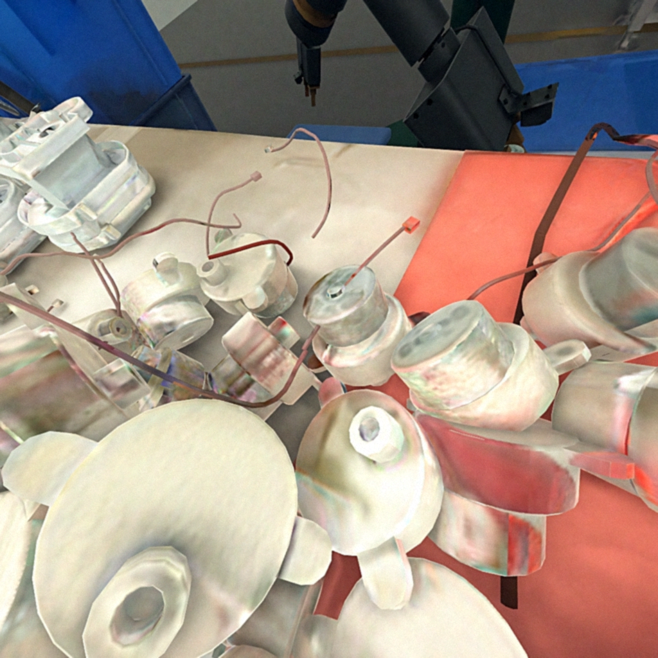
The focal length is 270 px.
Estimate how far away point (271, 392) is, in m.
0.075
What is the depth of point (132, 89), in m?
0.643
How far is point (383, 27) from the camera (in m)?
0.244
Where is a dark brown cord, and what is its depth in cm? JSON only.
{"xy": [547, 219], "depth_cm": 10.0}
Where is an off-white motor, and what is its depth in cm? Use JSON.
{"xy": [505, 373], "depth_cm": 5.3}
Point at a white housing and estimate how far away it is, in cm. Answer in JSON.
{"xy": [70, 165], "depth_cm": 14.4}
